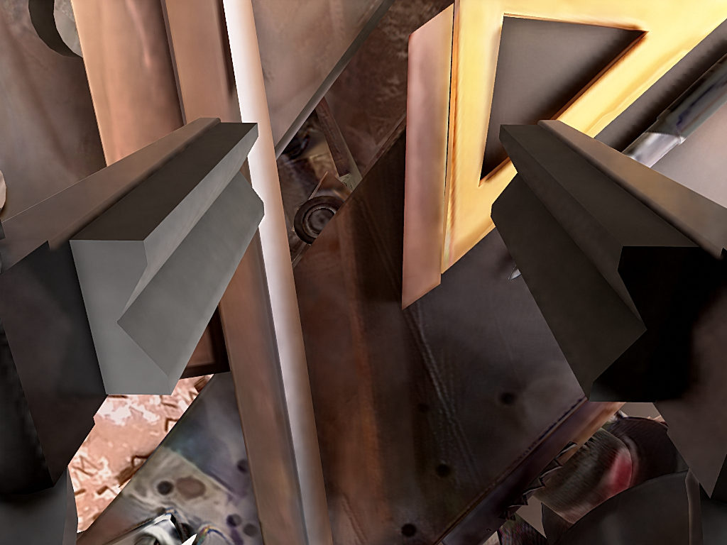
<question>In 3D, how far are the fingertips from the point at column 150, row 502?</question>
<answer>10.8 inches</answer>
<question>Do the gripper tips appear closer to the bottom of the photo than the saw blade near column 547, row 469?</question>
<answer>no</answer>
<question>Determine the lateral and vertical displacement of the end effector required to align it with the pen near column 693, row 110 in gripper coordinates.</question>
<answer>right 5.5 inches and down 0.5 inches</answer>
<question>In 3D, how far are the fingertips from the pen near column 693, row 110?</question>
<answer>7.8 inches</answer>
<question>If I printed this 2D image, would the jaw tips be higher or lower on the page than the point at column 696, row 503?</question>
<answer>higher</answer>
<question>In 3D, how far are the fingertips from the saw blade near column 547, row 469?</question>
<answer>9.5 inches</answer>
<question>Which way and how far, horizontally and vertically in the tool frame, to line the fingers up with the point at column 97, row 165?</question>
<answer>left 5.3 inches and down 1.6 inches</answer>
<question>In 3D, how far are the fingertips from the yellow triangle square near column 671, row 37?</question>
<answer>7.8 inches</answer>
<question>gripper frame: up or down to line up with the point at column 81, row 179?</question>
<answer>down</answer>
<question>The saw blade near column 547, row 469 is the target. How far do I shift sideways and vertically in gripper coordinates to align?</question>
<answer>right 3.6 inches and down 7.6 inches</answer>
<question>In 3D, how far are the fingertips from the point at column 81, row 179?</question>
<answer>8.3 inches</answer>
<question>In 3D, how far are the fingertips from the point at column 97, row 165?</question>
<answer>8.0 inches</answer>
